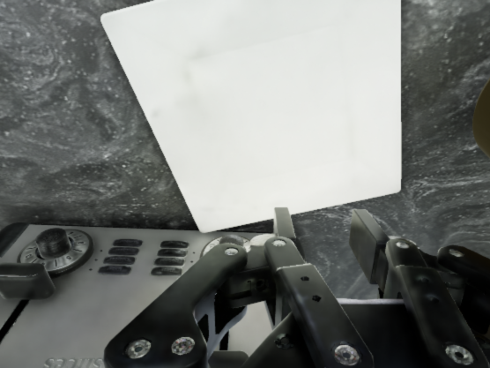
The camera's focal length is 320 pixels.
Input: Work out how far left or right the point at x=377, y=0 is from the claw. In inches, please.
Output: Right by 1.7 in.
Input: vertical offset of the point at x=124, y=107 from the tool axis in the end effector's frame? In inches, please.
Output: Up by 2.1 in.
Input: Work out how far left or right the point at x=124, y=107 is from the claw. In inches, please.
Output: Left by 5.3 in.
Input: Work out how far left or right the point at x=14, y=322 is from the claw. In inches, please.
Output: Left by 7.6 in.
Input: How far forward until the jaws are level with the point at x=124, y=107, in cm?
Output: 9.9 cm.
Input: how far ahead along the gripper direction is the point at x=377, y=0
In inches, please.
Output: 2.7 in.
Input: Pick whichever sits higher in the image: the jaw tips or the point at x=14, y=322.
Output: The jaw tips.
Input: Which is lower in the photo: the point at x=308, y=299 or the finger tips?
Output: The point at x=308, y=299.
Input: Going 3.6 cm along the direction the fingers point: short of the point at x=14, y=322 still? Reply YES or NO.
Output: NO.
